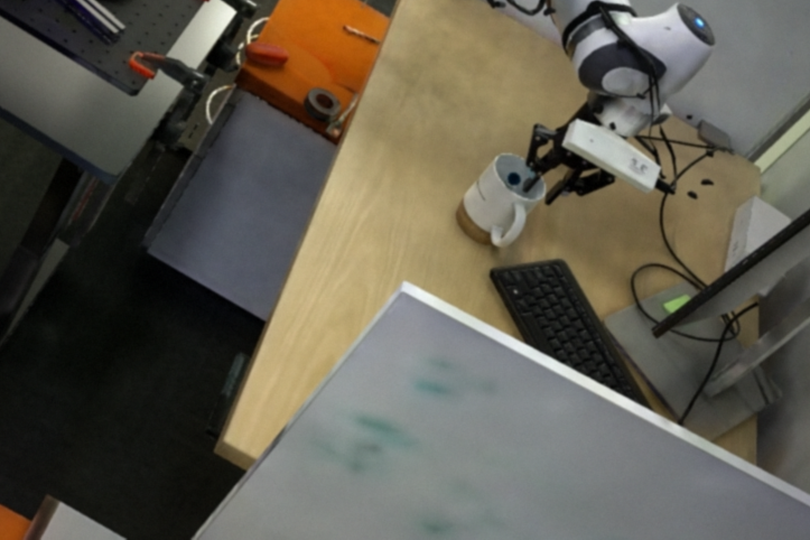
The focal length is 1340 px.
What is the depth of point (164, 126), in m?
1.796
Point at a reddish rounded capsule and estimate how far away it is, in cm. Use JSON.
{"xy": [259, 48], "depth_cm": 238.0}
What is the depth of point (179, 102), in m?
1.773
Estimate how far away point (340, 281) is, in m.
1.793
